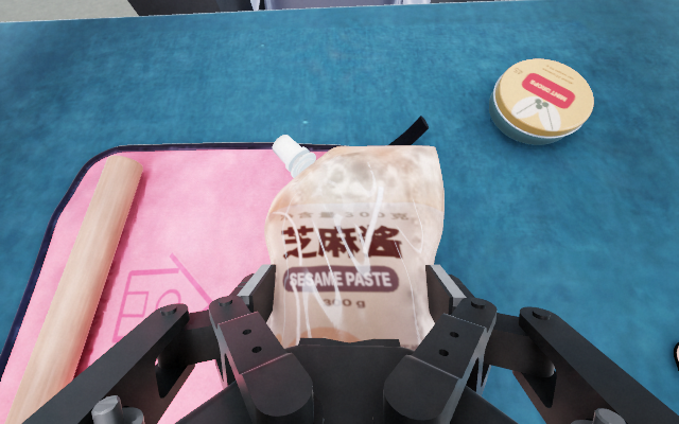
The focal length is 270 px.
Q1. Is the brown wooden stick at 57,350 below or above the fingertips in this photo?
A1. In the photo, the brown wooden stick at 57,350 is below the fingertips.

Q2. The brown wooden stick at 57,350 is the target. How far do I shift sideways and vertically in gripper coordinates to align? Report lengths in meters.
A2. The alignment correction needed for the brown wooden stick at 57,350 in the gripper's own frame is 0.19 m left and 0.06 m down.

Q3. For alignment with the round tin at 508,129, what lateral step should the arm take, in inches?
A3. 5 in right, more or less.

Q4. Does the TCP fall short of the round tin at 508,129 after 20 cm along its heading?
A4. Nope

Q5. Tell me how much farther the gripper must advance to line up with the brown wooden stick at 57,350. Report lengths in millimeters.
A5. 7 mm forward.

